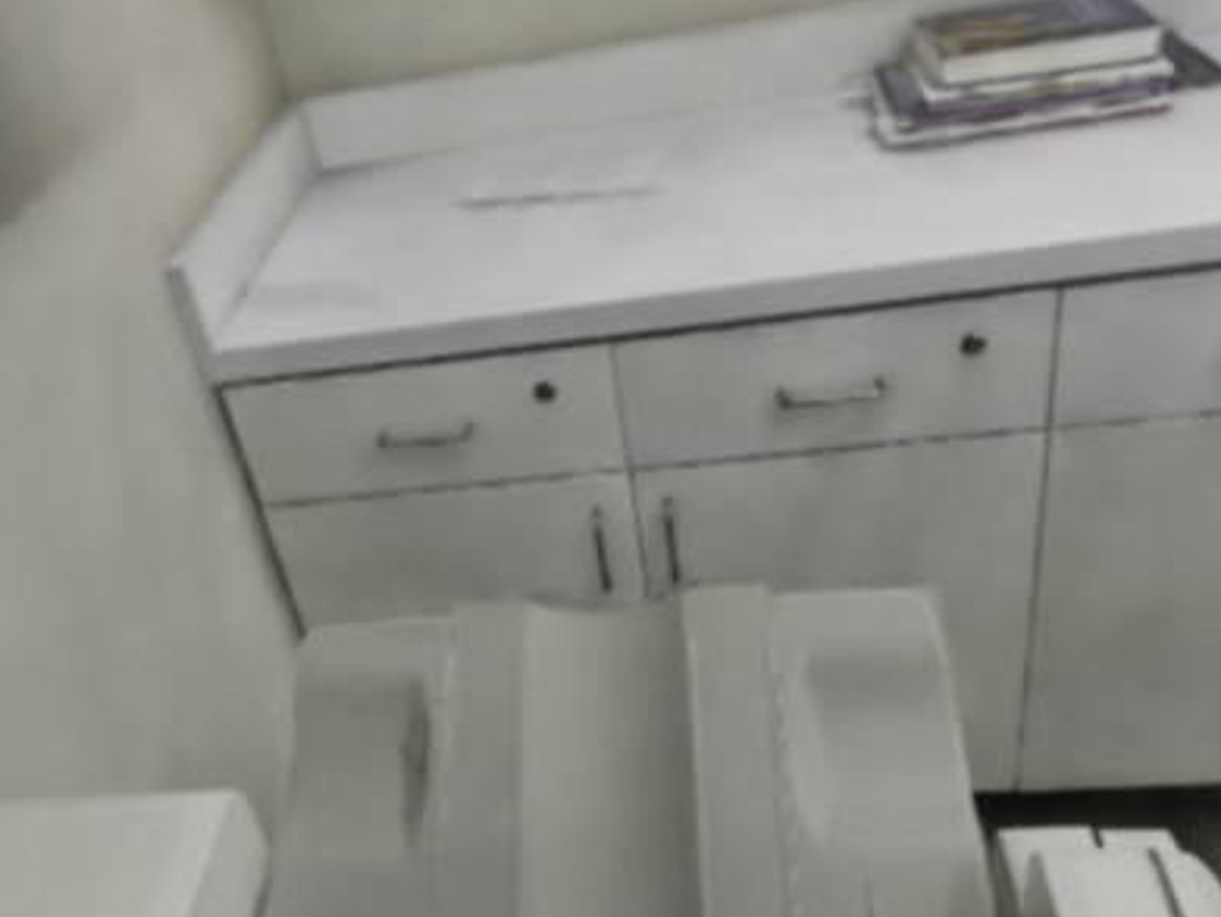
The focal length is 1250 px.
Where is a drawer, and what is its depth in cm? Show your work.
Location: (840, 370)
Edge pixels: (620, 409), (1051, 358)
Size in pixels = √((1051 − 620)² + (409 − 358)²) = 434 px
Real size ≈ 44.5 cm
Depth = focal length × real size / size in pixels = 1250 × 44.5 / 434 = 128.2 cm
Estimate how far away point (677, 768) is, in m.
0.62
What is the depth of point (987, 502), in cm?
139.4
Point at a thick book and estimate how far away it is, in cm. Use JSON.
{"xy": [956, 54], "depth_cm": 147.3}
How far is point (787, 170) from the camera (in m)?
1.50
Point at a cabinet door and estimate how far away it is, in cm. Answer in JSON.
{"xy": [1197, 611], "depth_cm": 144.7}
